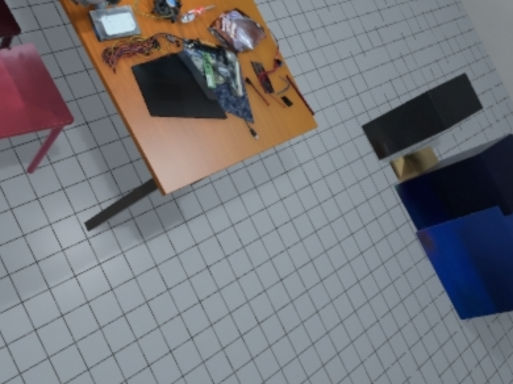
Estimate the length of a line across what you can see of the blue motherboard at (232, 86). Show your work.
True span ≈ 31.3 cm
Opposite edges: (200, 38), (252, 115)
Span in pixels = √((252 − 200)² + (115 − 38)²) = 93 px
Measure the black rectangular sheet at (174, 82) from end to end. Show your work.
True span ≈ 22.1 cm
Opposite edges: (164, 55), (189, 118)
Span in pixels = √((189 − 164)² + (118 − 55)²) = 68 px
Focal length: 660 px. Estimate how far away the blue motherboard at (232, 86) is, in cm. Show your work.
Depth = focal length × true span ÷ span in pixels = 660 × 31.3 ÷ 93 = 222.1 cm
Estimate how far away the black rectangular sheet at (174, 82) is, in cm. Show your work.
Depth = focal length × true span ÷ span in pixels = 660 × 22.1 ÷ 68 = 214.5 cm
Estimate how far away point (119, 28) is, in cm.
204.9
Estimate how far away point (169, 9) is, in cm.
217.8
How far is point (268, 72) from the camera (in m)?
2.362
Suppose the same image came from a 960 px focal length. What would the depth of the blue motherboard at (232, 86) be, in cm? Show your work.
Depth = focal length × true span ÷ span in pixels = 960 × 31.3 ÷ 93 = 323.1 cm
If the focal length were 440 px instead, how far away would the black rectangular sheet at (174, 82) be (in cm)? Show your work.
Depth = focal length × true span ÷ span in pixels = 440 × 22.1 ÷ 68 = 143.0 cm
